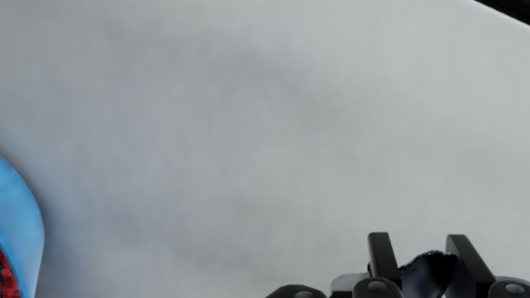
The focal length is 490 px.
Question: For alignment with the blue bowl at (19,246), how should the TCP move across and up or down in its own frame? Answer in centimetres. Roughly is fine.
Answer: Move 18cm left and 2cm down.

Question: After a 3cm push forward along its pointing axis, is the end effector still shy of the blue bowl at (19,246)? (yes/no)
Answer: Yes

